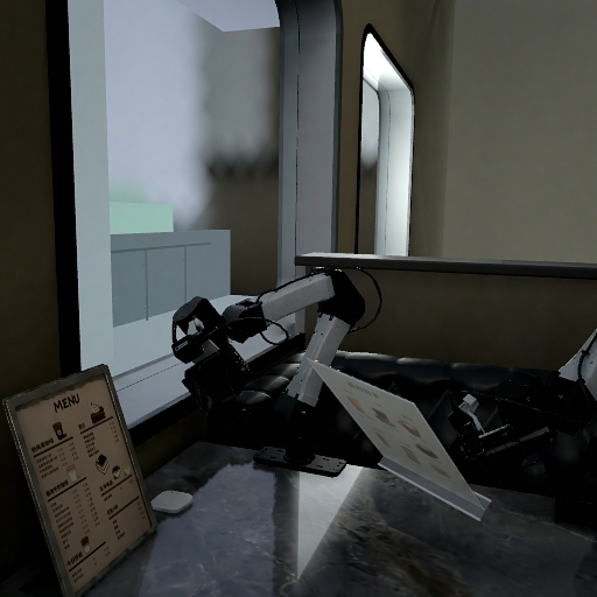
Q: Which one's further back, the menu stand at (86, 473) or the white rounded square at (180, 503)?
(1) the menu stand
(2) the white rounded square
A: 2
Q: How much distance separates the camera from the point at (215, 499)?
(1) 1.136 m
(2) 2.145 m
(3) 0.319 m
(4) 0.601 m
A: 1
Q: Order the point at (182, 480) and the point at (508, 484) by distance to the camera: which is closest?
(1) the point at (508, 484)
(2) the point at (182, 480)
A: 2
